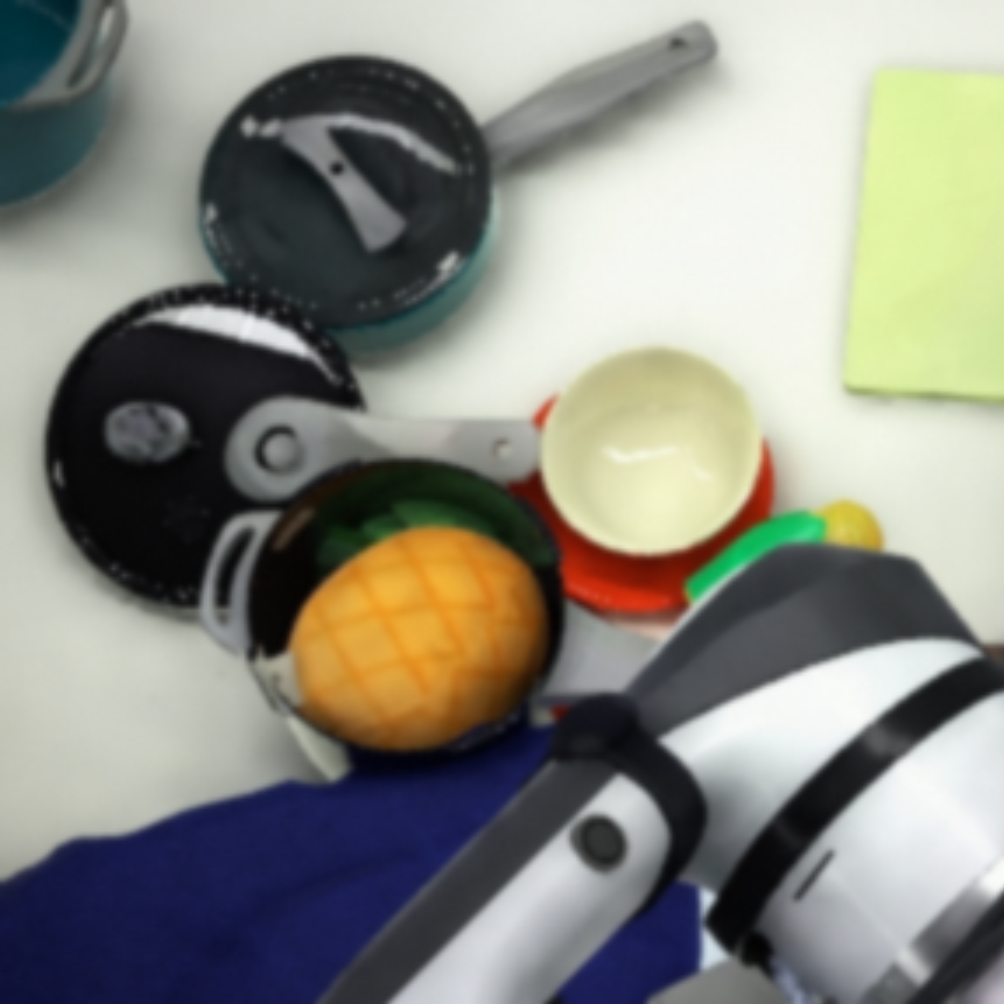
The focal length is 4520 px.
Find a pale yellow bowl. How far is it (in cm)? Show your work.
Position in the image: (627, 414)
Opposite edges: (543, 451), (761, 451)
Apparent span = 761 - 543 = 218 px
Physical span ≈ 8.1 cm
Distance = focal length × physical span / apparent span = 4520 × 8.1 / 218 = 167.9 cm
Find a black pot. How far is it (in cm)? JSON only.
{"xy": [578, 645], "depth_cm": 159.9}
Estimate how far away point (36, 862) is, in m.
1.658
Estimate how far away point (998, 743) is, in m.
1.181
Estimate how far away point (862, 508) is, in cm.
166.0
